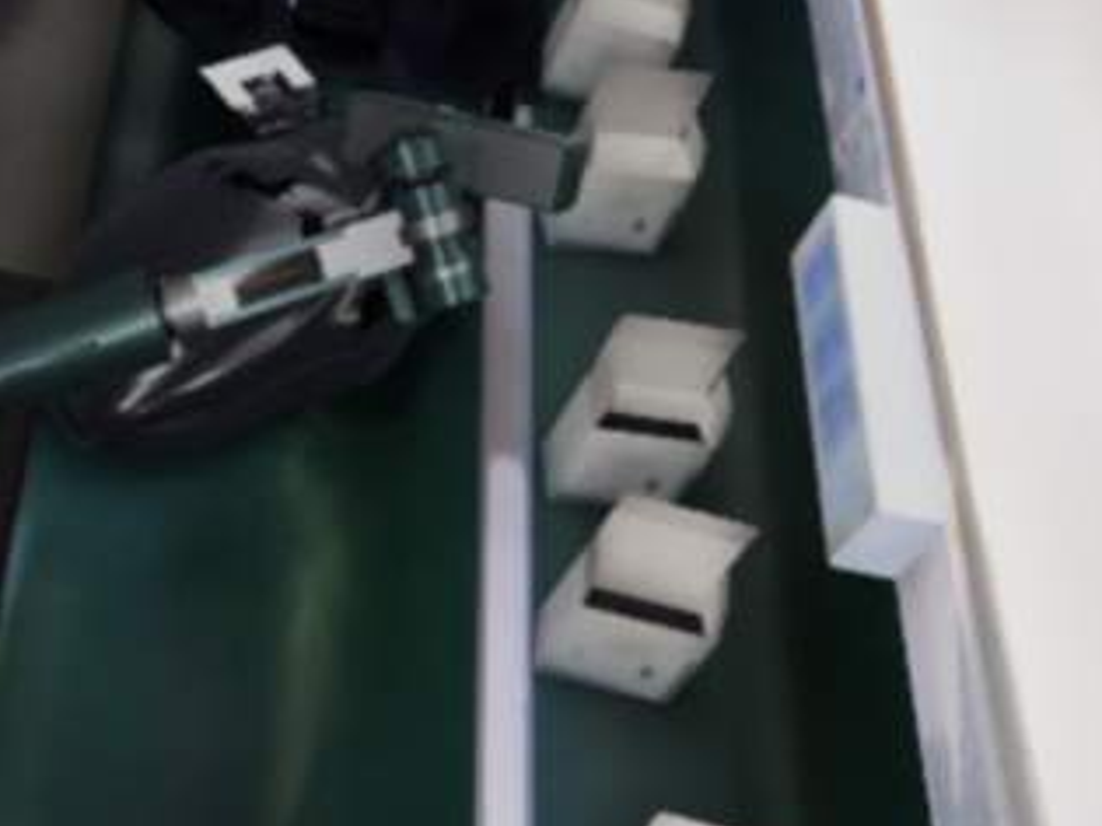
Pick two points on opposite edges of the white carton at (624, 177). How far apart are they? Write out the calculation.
Real span ≈ 16.4 cm
Edge pixels: (595, 247), (671, 70)
Span in pixels = sqrt((671 - 595)^2 + (247 - 70)^2) = 193 px
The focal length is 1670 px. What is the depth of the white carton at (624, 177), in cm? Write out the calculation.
Distance from the camera = focal length * real span / span in pixels = 1670 * 16.4 / 193 = 141.9 cm
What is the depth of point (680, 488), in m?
1.298
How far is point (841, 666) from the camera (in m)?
1.297
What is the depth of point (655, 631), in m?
1.151
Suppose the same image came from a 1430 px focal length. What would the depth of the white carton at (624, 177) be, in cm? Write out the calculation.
Distance from the camera = focal length * real span / span in pixels = 1430 * 16.4 / 193 = 121.5 cm
